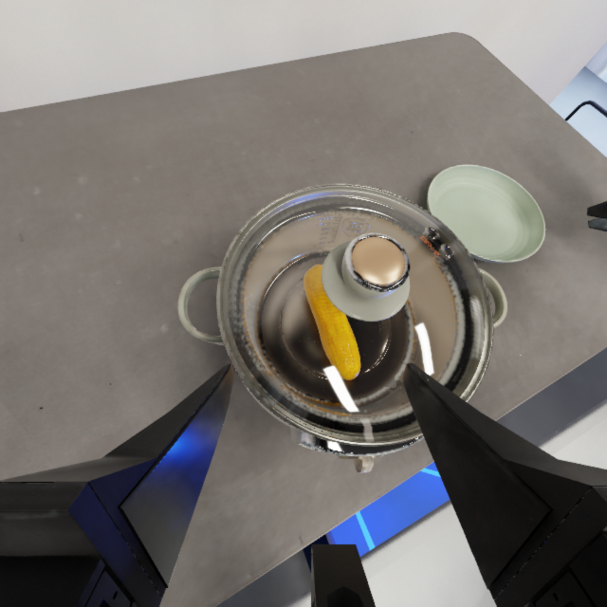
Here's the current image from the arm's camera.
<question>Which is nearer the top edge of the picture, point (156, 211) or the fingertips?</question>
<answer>point (156, 211)</answer>
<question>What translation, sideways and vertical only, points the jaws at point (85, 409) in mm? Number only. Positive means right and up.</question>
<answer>-255, -150</answer>
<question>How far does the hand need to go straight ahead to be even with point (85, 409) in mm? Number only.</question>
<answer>109</answer>
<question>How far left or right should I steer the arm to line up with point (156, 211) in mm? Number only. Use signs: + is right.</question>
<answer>-234</answer>
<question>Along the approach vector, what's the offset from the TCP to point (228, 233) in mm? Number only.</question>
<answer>299</answer>
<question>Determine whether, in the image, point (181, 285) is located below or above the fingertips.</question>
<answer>above</answer>
